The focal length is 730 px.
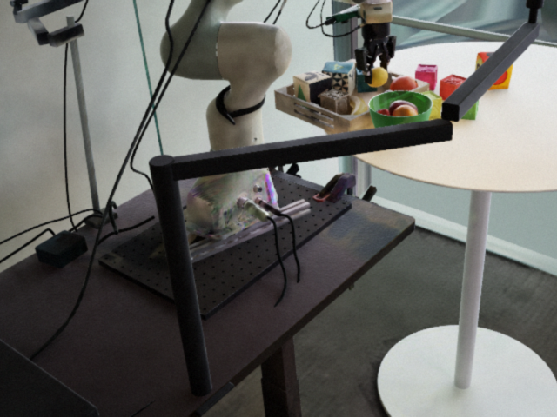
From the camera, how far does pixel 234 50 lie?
1.335m

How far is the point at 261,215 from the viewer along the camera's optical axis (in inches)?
55.83

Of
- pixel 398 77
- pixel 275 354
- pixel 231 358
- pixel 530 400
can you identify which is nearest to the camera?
pixel 231 358

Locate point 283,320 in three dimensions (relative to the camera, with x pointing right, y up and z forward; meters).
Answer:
(0.008, -0.198, 1.293)

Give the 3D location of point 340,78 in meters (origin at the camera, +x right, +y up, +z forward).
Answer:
(0.167, 0.348, 1.954)

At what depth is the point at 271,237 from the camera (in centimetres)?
149.6

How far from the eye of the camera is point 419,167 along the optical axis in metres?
1.655

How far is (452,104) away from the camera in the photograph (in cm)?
97.6

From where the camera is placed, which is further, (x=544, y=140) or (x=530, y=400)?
(x=530, y=400)

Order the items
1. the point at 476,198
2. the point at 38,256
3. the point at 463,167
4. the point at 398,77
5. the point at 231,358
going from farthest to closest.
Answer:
the point at 476,198, the point at 398,77, the point at 463,167, the point at 38,256, the point at 231,358

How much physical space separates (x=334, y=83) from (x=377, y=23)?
0.699 ft

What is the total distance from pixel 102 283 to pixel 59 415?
0.431 m

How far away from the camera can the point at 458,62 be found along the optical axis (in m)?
2.164

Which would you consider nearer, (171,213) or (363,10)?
(171,213)

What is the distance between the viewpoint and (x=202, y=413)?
1.127 m

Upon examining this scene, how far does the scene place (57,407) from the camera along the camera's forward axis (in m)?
1.034

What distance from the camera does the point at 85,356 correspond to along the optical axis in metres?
1.251

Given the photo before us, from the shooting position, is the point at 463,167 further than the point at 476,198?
No

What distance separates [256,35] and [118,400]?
67.8 cm

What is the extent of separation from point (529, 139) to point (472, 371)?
99.7 centimetres

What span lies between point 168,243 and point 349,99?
1.010m

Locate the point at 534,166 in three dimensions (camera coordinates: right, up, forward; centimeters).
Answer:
(57.1, 9.4, 162.3)

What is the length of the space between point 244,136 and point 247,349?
42.9cm
